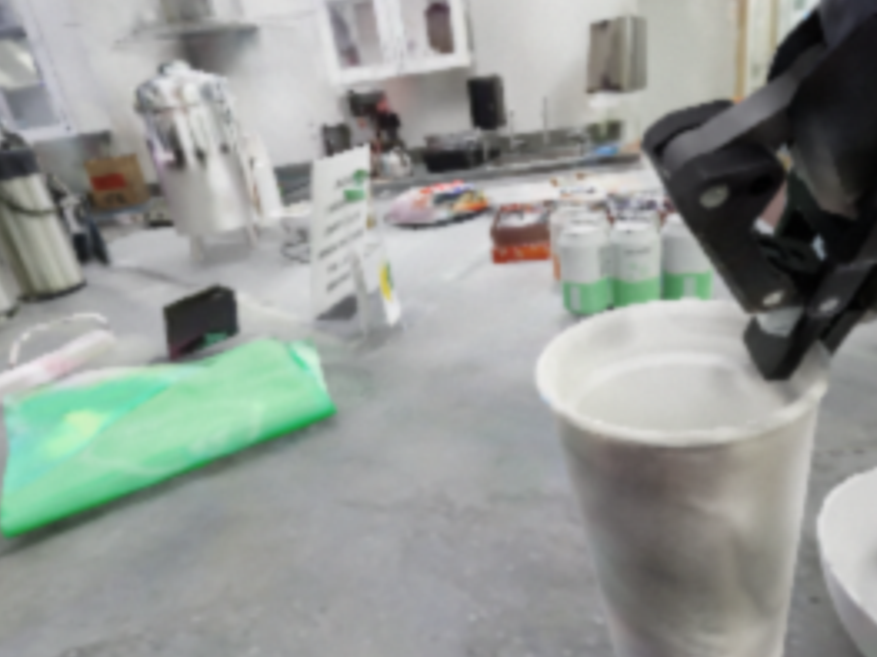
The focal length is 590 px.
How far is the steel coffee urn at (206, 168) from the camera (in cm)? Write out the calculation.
True size ≈ 39.3 cm
Opposite edges: (171, 63), (227, 229)
Size in pixels = sqrt((227 - 171)^2 + (229 - 63)^2) = 175 px
Distance from the camera = focal length * true size / size in pixels = 590 * 39.3 / 175 = 132.5 cm
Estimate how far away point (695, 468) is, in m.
0.165
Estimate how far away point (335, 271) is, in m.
1.007
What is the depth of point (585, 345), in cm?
23.3
